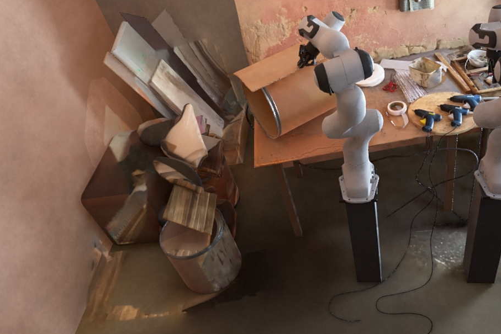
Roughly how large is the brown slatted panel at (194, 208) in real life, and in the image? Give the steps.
True span ≈ 27.6 cm
Opposite edges: (169, 199), (214, 215)
Span in the image = √((214 - 169)² + (215 - 199)²) = 48 px
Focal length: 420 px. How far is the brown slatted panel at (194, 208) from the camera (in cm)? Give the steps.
Distance = focal length × true span / span in the image = 420 × 27.6 / 48 = 241.5 cm
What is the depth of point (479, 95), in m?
2.230
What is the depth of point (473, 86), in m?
2.326
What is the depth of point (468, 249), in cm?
226.9
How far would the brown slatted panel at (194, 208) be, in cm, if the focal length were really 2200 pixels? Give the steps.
Distance = focal length × true span / span in the image = 2200 × 27.6 / 48 = 1265.0 cm
